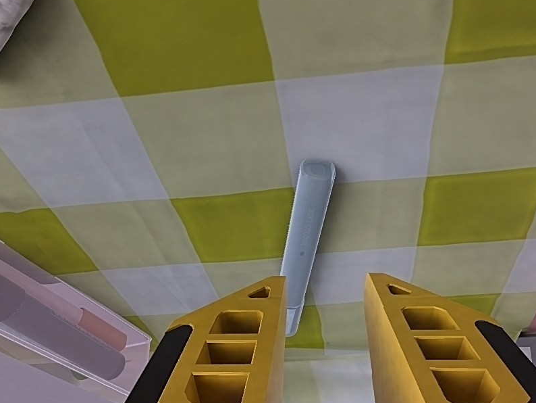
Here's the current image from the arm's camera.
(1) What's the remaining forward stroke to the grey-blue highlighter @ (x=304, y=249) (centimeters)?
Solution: 6.1
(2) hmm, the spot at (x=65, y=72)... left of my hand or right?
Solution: left
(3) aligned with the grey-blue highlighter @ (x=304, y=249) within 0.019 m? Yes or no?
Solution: no
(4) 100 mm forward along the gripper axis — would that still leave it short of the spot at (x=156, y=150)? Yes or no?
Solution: no
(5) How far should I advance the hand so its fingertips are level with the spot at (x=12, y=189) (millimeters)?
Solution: 64
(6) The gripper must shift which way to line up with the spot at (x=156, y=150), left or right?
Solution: left
